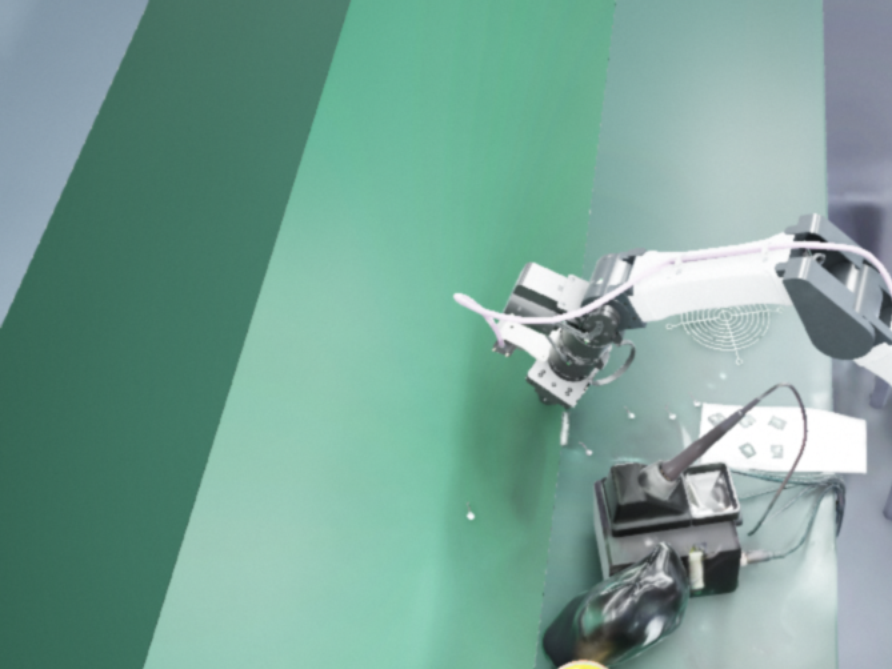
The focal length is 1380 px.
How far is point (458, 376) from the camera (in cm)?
176.4
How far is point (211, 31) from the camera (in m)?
2.227
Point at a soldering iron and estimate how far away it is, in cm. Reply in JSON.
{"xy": [684, 459], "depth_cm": 144.3}
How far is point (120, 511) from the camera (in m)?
1.662
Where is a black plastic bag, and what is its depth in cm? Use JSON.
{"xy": [647, 597], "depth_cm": 143.5}
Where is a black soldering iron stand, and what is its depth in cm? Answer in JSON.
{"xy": [684, 500], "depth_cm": 149.6}
